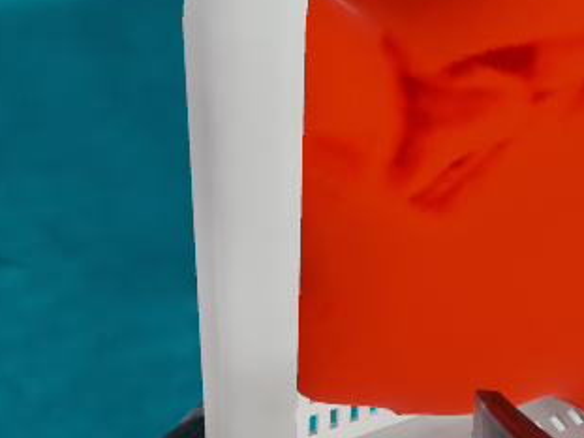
Input: In terms of distance from the camera, by what margin does pixel 558,408 exceed pixel 519,81? I need it in millimeters.
Output: 135mm
Input: Which one's further back, pixel 333,93 or pixel 462,408?
Output: pixel 462,408
Input: Would you say pixel 562,119 is behind pixel 276,418, depth-wise, from the camera's view? (yes/no)
Output: yes
Input: Pixel 547,265 is how far from the camera? I need it in millimeters.
Output: 192mm
Input: Distance of pixel 519,81 relative to pixel 462,408? I need it in millimeters.
Output: 125mm
